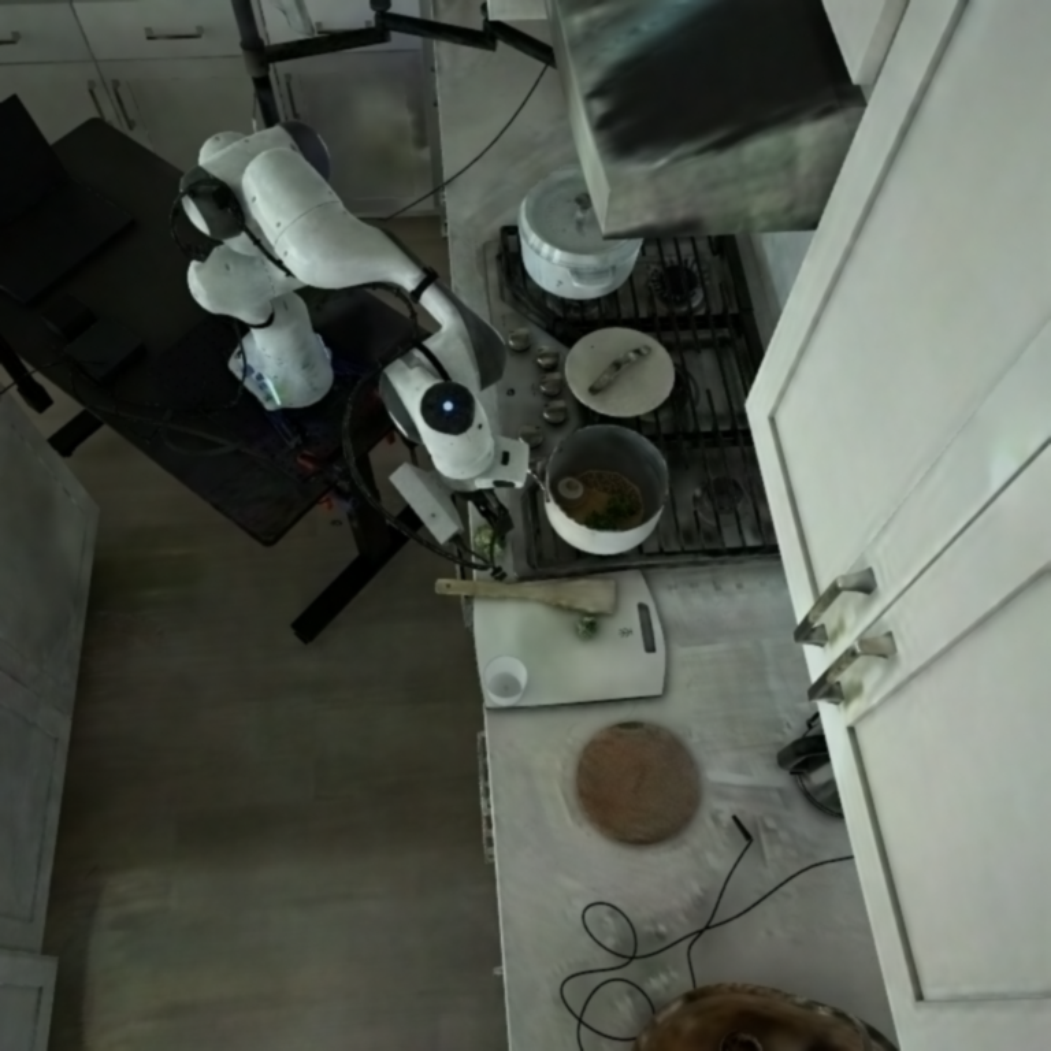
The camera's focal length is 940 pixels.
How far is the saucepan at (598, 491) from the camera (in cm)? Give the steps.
Physical size ≈ 21.0 cm
Edges: (548, 517), (663, 459)
Apparent size = √((663 - 548)² + (517 - 459)²) = 129 px
Depth = focal length × physical size / apparent size = 940 × 21.0 / 129 = 153.0 cm
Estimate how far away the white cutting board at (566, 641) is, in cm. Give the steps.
Physical size ≈ 31.0 cm
Edges: (475, 652), (662, 631)
Apparent size = √((662 - 475)² + (652 - 631)²) = 188 px
Depth = focal length × physical size / apparent size = 940 × 31.0 / 188 = 155.0 cm
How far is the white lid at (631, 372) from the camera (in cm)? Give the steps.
Physical size ≈ 20.2 cm
Edges: (565, 372), (674, 372)
Apparent size = 674 - 565 = 109 px
Depth = focal length × physical size / apparent size = 940 × 20.2 / 109 = 174.2 cm
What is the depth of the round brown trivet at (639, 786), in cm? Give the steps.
Physical size ≈ 18.5 cm
Edges: (592, 739), (681, 827)
Apparent size = √((681 - 592)² + (827 - 739)²) = 125 px
Depth = focal length × physical size / apparent size = 940 × 18.5 / 125 = 139.1 cm
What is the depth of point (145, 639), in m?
2.513
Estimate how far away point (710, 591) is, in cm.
159.7
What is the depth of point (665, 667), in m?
1.523
